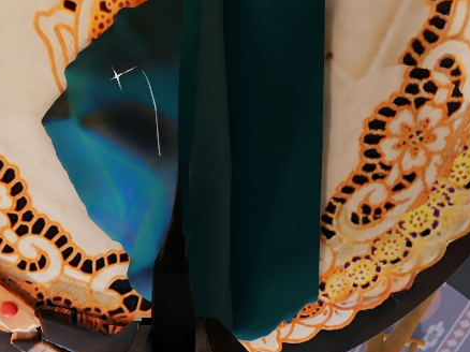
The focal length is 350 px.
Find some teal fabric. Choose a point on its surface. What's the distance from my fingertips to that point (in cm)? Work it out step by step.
Where the fingertips would meet: pixel (174, 343), depth ~ 8.0 cm
Teal fabric: pixel (179, 167), depth ~ 7.5 cm
Ahead = object depth - fingertip depth = 7.5 - 8.0 = -0.5 cm
Right of the fingertips ~ 0.1 cm
Down from the fingertips ~ -4.0 cm
Straight-line distance = sqrt(ahead**2 + right**2 + down**2) = sqrt((-0.5)**2 + 0.1**2 + (-4.0)**2) = 4.0 cm
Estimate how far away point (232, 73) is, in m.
0.135
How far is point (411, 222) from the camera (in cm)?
20.8
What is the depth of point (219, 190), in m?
0.114
